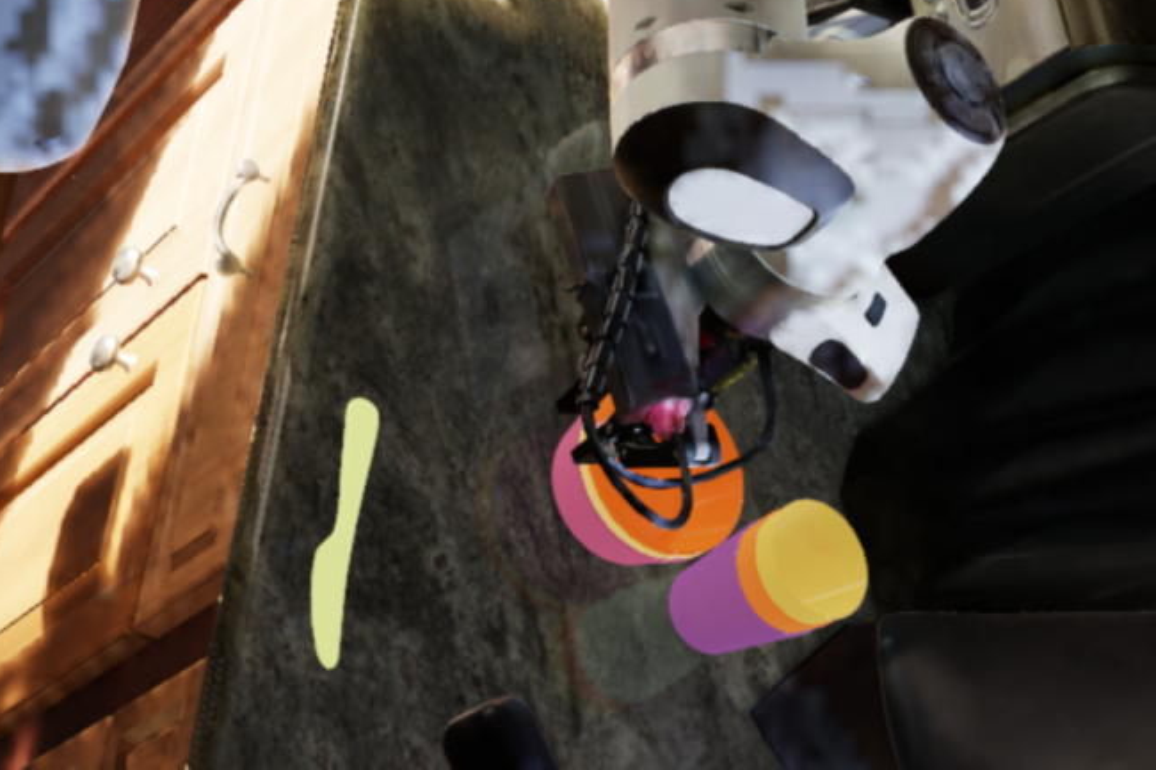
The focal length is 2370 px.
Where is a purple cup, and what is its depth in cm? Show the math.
Position in the image: (696, 614)
Opposite edges: (707, 555), (752, 646)
Span in pixels = √((752 − 707)² + (646 − 555)²) = 102 px
True span ≈ 6.3 cm
Depth = focal length × true span ÷ span in pixels = 2370 × 6.3 ÷ 102 = 146.4 cm
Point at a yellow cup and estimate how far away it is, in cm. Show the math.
Position in the image: (817, 578)
Opposite edges: (777, 512), (846, 615)
Span in pixels = √((846 − 777)² + (615 − 512)²) = 124 px
True span ≈ 7.7 cm
Depth = focal length × true span ÷ span in pixels = 2370 × 7.7 ÷ 124 = 147.2 cm
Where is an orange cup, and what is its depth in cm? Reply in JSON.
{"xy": [747, 559], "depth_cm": 145.7}
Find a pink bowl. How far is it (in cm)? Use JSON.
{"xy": [569, 505], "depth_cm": 149.2}
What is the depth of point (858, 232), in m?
1.125
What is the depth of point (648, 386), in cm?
115.0
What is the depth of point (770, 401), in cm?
119.6
